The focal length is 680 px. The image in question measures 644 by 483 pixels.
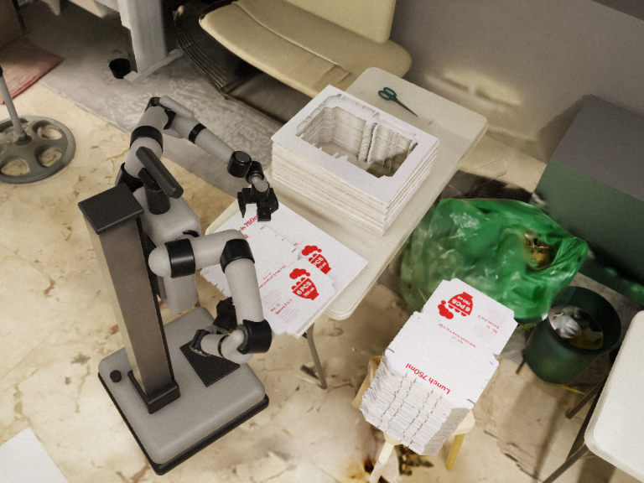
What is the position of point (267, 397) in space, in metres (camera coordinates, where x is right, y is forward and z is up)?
(-0.207, 2.594, -0.600)

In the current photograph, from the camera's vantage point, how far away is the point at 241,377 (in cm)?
253.4

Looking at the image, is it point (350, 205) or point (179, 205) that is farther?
point (350, 205)

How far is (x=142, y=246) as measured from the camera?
1.791 metres

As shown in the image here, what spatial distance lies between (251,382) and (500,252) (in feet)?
3.670

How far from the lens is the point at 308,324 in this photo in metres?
2.086

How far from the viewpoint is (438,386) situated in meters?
1.910

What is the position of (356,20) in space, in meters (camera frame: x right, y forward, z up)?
(0.177, 3.447, 1.126)

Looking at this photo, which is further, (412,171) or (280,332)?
(412,171)

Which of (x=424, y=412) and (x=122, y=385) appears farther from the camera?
(x=122, y=385)

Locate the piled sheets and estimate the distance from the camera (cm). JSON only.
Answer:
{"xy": [393, 419], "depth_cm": 214.1}

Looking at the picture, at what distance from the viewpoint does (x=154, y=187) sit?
66.04 inches

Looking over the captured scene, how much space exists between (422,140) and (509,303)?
0.724m

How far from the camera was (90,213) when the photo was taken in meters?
1.650

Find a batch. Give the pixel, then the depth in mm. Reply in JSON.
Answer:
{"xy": [459, 350], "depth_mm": 1984}

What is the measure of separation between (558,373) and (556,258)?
46.9 centimetres

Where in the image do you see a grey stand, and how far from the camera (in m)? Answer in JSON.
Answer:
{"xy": [30, 152], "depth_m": 3.335}

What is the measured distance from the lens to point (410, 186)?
2.339 metres

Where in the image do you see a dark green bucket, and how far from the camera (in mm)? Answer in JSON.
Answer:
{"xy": [553, 340], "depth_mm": 2635}

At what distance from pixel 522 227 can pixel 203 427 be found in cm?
151.4

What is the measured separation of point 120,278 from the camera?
1.809m
